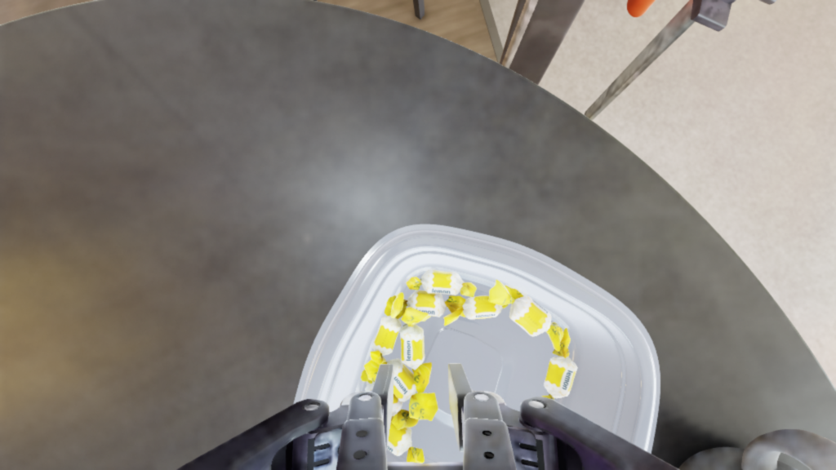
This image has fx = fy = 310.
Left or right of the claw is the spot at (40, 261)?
left
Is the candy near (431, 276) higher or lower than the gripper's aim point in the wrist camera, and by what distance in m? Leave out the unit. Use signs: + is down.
-0.051
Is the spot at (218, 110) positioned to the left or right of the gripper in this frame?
left
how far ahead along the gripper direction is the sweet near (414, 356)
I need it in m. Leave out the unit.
0.040
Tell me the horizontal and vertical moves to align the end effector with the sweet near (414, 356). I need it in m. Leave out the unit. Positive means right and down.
(-0.004, +0.000)
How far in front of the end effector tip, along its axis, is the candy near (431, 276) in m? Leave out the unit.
0.039
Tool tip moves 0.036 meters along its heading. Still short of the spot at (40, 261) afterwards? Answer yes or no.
Yes
